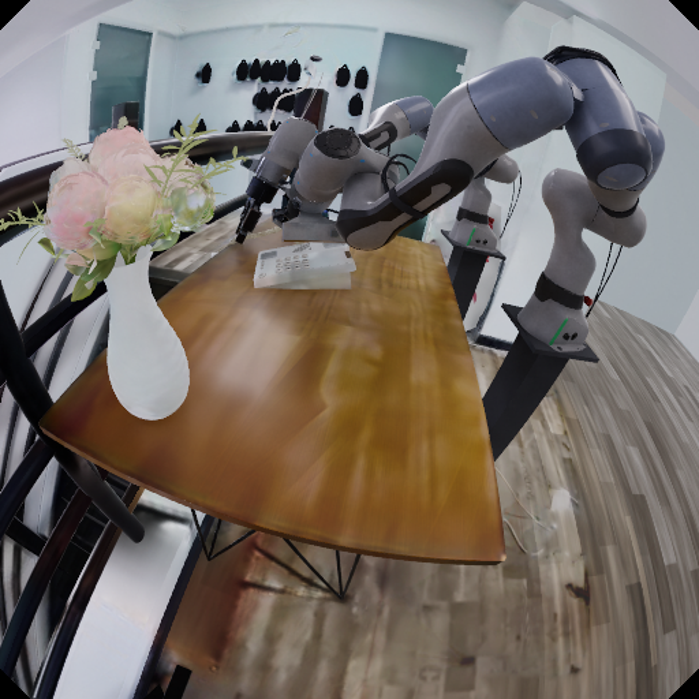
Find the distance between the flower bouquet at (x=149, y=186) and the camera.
Around 6.6in.
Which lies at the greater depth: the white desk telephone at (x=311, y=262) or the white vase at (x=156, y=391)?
The white desk telephone.
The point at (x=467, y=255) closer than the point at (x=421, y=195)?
No.
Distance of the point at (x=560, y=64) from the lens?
Around 9.2in.
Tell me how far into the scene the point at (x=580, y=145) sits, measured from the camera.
Around 10.3in.
